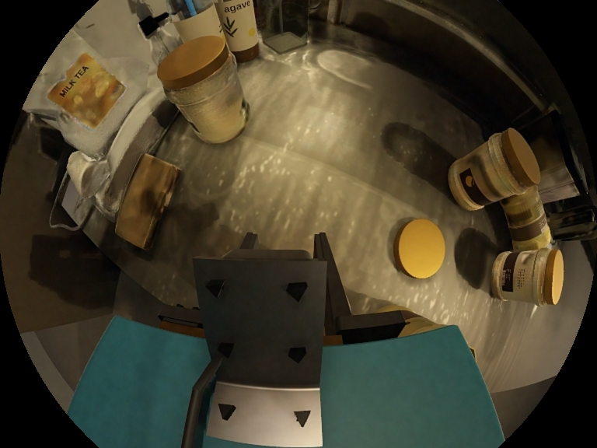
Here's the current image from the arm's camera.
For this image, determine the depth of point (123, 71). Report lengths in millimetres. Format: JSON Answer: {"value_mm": 195}
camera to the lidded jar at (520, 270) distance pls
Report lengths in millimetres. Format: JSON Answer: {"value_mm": 200}
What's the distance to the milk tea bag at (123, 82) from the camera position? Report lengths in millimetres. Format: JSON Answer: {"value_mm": 207}
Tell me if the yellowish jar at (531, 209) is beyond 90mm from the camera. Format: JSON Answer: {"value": true}
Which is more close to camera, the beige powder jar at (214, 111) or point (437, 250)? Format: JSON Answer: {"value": "beige powder jar at (214, 111)"}
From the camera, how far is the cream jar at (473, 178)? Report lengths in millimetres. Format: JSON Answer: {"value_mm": 232}
